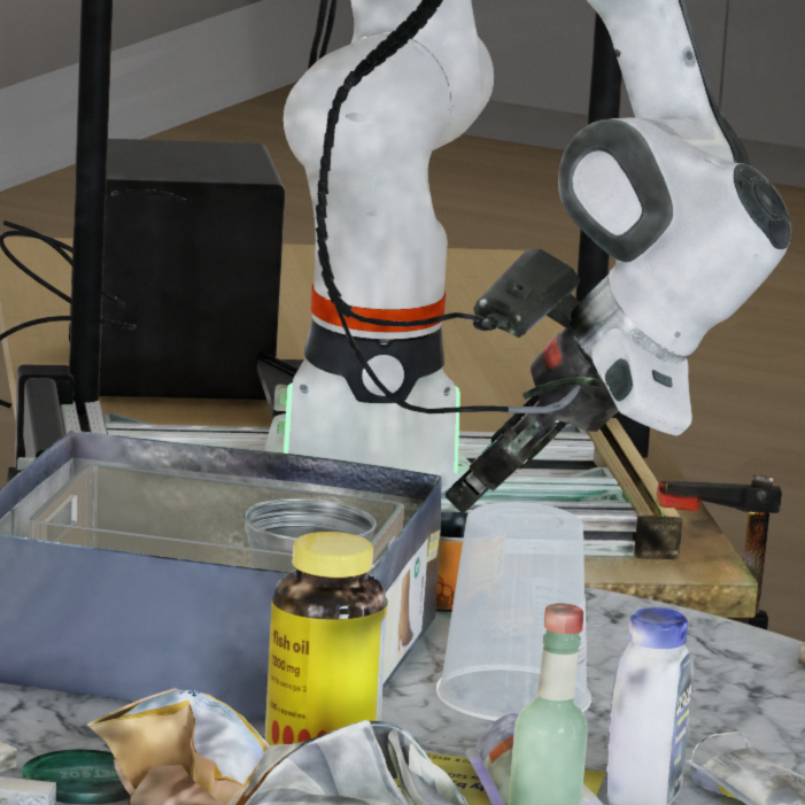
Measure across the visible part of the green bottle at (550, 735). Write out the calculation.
Real span ≈ 4.8 cm
Edge pixels: (514, 732), (586, 738)
Span in pixels = √((586 − 514)² + (738 − 732)²) = 72 px
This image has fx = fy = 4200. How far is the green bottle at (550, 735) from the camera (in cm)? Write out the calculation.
Distance = focal length × real span ÷ span in pixels = 4200 × 4.8 ÷ 72 = 280.0 cm
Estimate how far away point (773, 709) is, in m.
3.12
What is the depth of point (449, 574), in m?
3.29
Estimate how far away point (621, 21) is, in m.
3.28
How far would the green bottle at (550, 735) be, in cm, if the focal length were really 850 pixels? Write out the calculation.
Distance = focal length × real span ÷ span in pixels = 850 × 4.8 ÷ 72 = 56.7 cm
